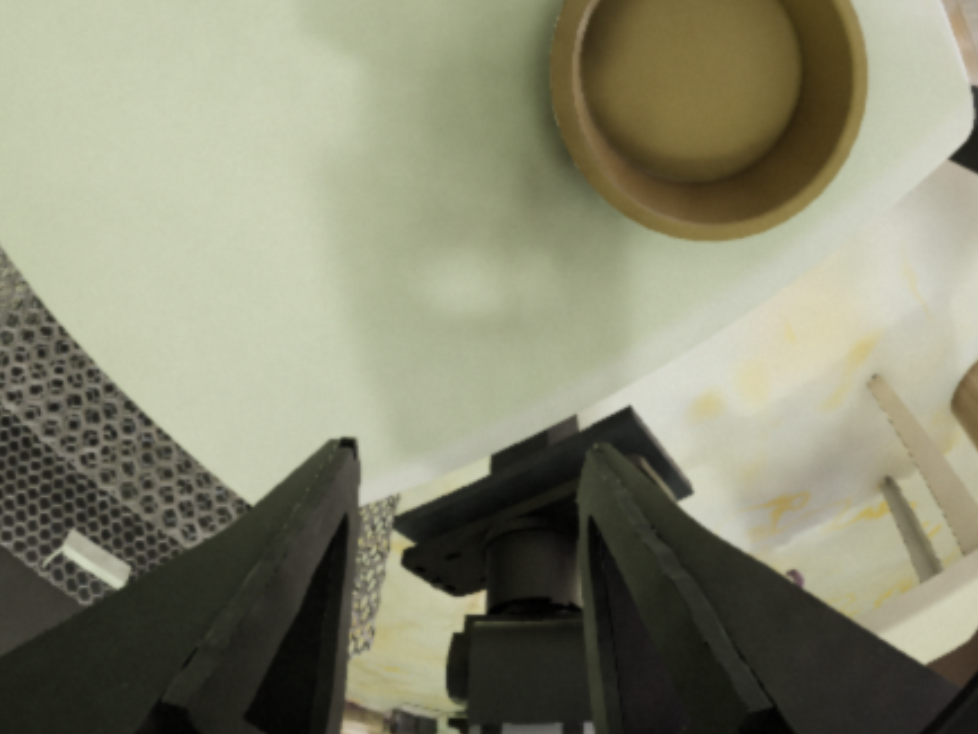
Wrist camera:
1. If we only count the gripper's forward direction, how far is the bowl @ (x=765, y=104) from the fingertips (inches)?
3.7 inches
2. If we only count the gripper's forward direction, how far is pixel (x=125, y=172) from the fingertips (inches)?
4.4 inches
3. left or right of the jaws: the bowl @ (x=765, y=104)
right
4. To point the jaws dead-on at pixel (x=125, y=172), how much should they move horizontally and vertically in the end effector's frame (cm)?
left: 14.3 centimetres, up: 3.7 centimetres
